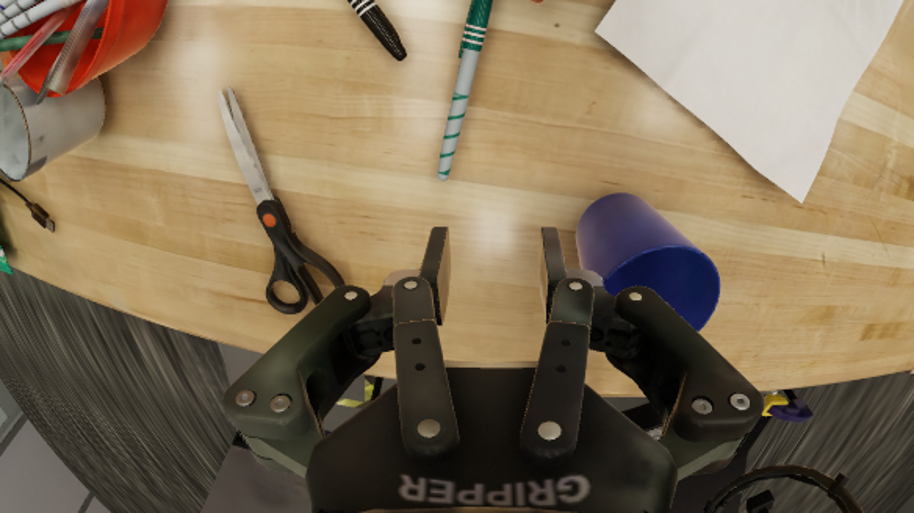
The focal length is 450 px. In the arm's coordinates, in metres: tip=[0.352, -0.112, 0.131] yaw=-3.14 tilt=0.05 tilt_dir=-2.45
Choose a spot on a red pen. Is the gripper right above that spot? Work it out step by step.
Red pen: at (46, 30)
Where the gripper would land: (490, 151)
Offset right in the picture ≈ -0.304 m
Offset up in the picture ≈ 0.123 m
Picture right, in the arm's axes = (cos(yaw), sin(yaw)) = (cos(-3.14), sin(-3.14)) = (-1.000, -0.002)
Picture up, in the arm's axes = (-sin(yaw), cos(yaw)) = (0.002, -1.000)
Move = offset right · picture right + offset up · picture up = -0.304 · (-1.000, -0.002) + 0.123 · (0.002, -1.000) = (0.304, -0.122) m
Target = tip + move = (0.352, -0.112) + (0.304, -0.122) = (0.656, -0.234) m
Distance to move = √(0.304² + (-0.122)²) = 0.328 m
Lined up (within 0.02 m)? 0.328 ≥ 0.02, so no
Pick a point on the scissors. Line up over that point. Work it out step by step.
Scissors: at (291, 249)
Where the gripper would land: (490, 151)
Offset right in the picture ≈ -0.147 m
Offset up in the picture ≈ -0.066 m
Picture right, in the arm's axes = (cos(yaw), sin(yaw)) = (cos(-3.14), sin(-3.14)) = (-1.000, -0.002)
Picture up, in the arm's axes = (-sin(yaw), cos(yaw)) = (0.002, -1.000)
Move = offset right · picture right + offset up · picture up = -0.147 · (-1.000, -0.002) + (-0.066) · (0.002, -1.000) = (0.147, 0.066) m
Target = tip + move = (0.352, -0.112) + (0.147, 0.066) = (0.499, -0.046) m
Distance to move = √(0.147² + 0.066²) = 0.161 m
Lined up before the move (within 0.02 m)? 0.161 ≥ 0.02, so no
